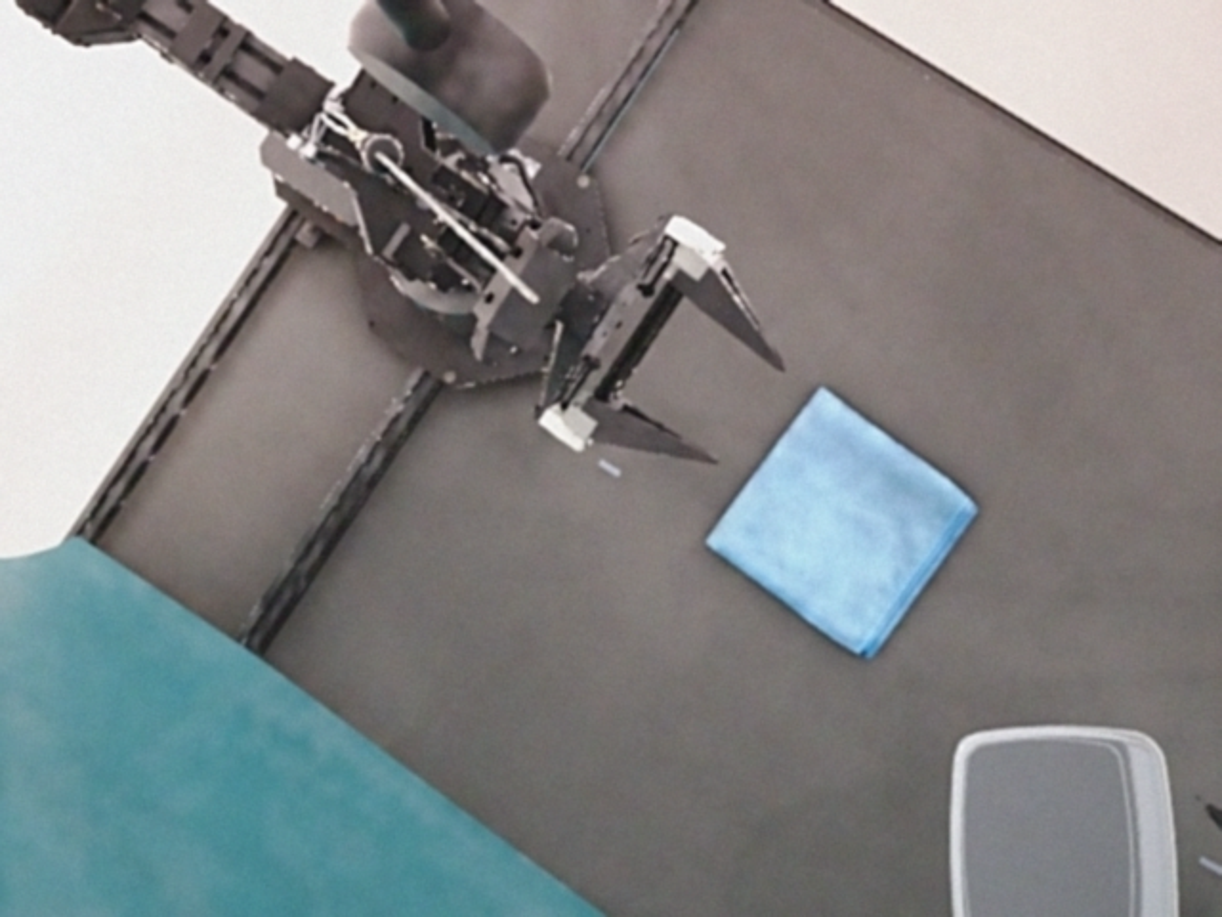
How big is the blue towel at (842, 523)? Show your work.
True span ≈ 15.7 cm
Edge pixels: (762, 464), (924, 583)
Apparent span = √((924 - 762)² + (583 - 464)²) = 201 px
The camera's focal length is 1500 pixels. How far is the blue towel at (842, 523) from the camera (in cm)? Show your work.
Distance from the camera = focal length × true span / apparent span = 1500 × 15.7 / 201 = 117.2 cm
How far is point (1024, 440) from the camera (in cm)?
118.1
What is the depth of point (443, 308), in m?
1.139
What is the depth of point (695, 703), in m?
1.196
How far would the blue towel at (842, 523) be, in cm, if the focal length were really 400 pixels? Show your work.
Distance from the camera = focal length × true span / apparent span = 400 × 15.7 / 201 = 31.2 cm
